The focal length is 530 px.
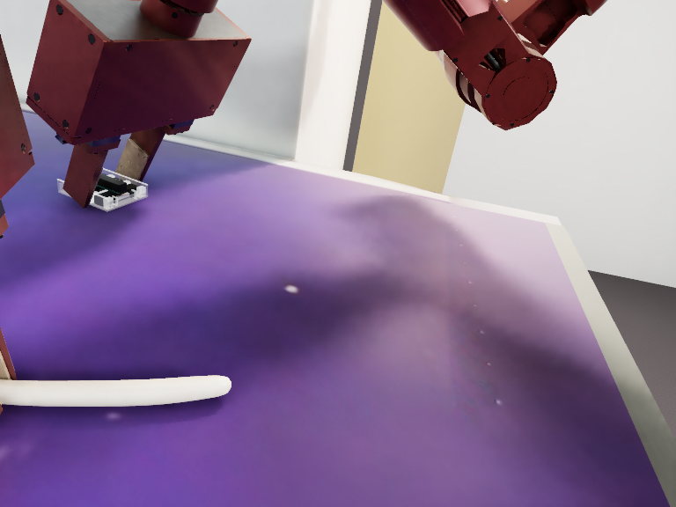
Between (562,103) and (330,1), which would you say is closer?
(330,1)

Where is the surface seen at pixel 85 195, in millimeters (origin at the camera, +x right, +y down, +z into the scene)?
(-189, -43, 401)

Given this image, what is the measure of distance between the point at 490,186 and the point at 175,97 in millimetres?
1990

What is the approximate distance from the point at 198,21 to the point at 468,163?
195.9cm

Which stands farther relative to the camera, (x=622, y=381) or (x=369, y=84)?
(x=369, y=84)

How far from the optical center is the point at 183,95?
386mm

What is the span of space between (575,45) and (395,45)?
1.036m

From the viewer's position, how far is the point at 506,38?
415 millimetres

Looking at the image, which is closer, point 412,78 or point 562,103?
point 412,78

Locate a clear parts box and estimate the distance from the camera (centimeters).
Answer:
(108,202), 40.6 centimeters

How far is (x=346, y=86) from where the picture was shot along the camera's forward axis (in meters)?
1.001

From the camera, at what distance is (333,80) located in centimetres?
79.4

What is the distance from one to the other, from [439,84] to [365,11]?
0.591m

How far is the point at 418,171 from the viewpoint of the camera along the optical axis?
5.684ft

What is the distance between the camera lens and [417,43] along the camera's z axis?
53.72 inches

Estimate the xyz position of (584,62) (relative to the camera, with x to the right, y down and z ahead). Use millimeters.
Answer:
(907, -706, 1965)

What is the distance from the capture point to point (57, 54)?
1.001ft

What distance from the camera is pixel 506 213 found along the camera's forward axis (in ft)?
1.812
